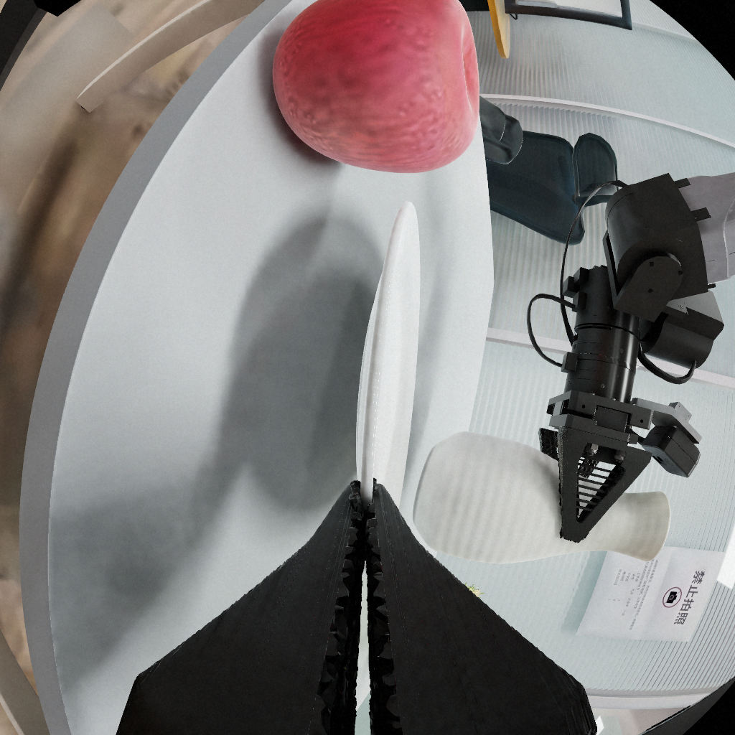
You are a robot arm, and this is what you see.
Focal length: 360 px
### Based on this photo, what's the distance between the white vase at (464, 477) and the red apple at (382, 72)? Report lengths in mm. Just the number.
227

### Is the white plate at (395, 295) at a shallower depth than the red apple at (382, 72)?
No.

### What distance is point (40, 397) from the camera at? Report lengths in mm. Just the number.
62

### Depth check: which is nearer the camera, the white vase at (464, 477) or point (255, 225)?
point (255, 225)

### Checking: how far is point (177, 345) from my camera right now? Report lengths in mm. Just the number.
84

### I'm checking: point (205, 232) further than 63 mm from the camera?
Yes.

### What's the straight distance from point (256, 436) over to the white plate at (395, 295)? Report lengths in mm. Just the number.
81

